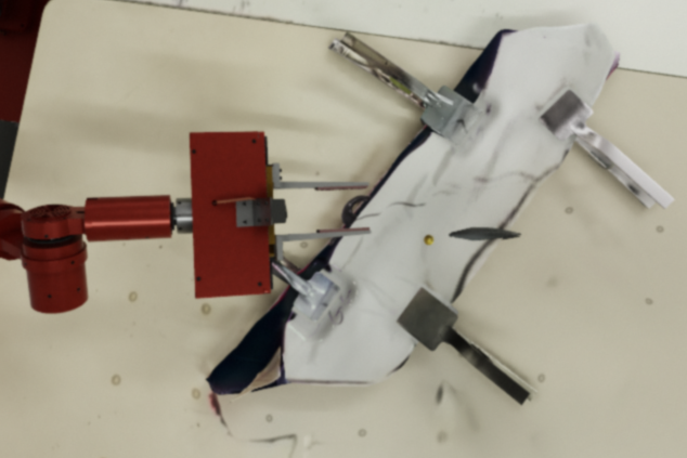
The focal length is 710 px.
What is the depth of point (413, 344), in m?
0.832
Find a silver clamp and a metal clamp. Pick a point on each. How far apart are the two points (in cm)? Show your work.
Silver clamp: pixel (572, 120), depth ≈ 82.8 cm
Metal clamp: pixel (429, 324), depth ≈ 82.7 cm
Offset in the image plane ≈ 29.1 cm
Depth offset = 82.8 - 82.7 = 0.1 cm
Total distance = √(offset in the image plane² + depth offset²) = √(29.1² + 0.1²) = 29.1 cm
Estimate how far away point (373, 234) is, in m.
0.830
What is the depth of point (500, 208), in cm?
81.5
